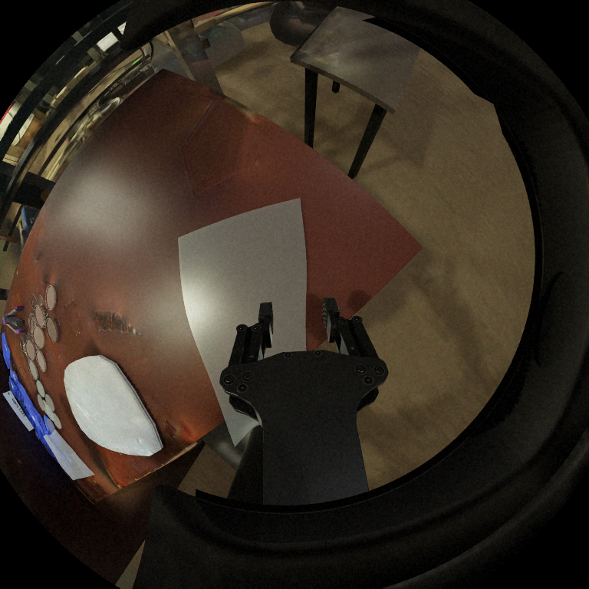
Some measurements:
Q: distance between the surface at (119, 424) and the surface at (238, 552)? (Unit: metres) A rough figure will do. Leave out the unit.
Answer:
0.36
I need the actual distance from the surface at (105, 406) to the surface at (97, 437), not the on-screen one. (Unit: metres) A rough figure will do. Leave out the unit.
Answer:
0.09
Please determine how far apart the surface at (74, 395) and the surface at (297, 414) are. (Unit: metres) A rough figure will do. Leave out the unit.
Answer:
0.39
